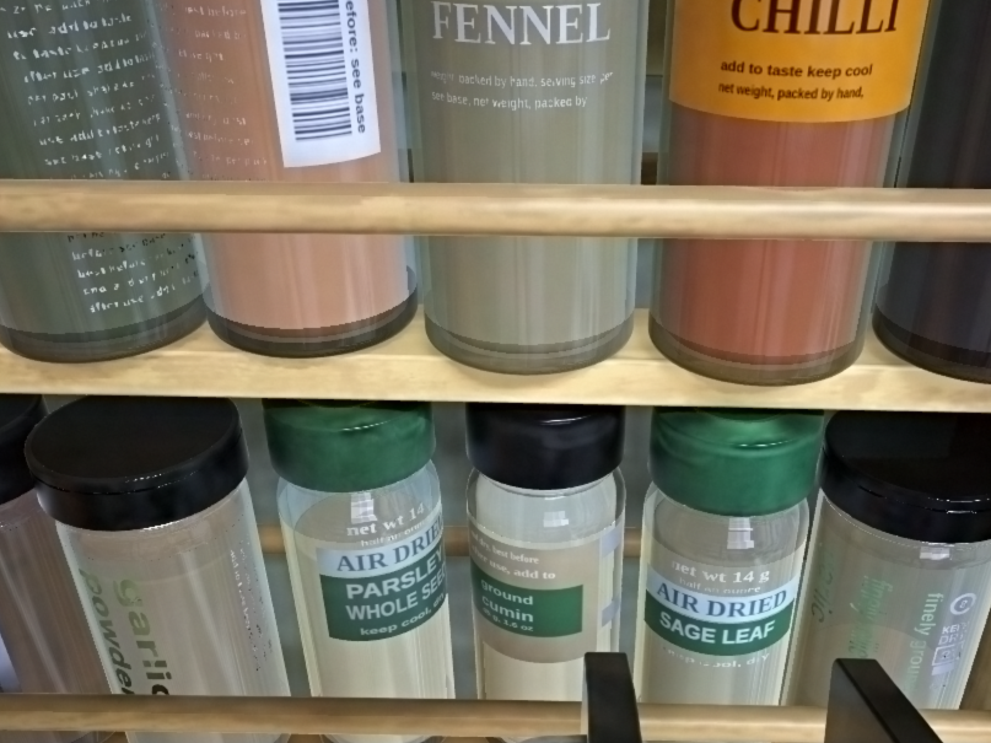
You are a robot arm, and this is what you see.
1. In the left-right direction, how far is the surface at 598,375 from the fingers?
1.9 cm to the left
2. In the left-right direction, how far is the surface at 655,604 from the fingers?
0.3 cm to the left
3. How much reach is still needed along the approach axis to get level with the surface at 598,375?
6.3 cm
4. How far in the gripper's pointing direction does the surface at 655,604 lie beyond the fingertips?
8.5 cm
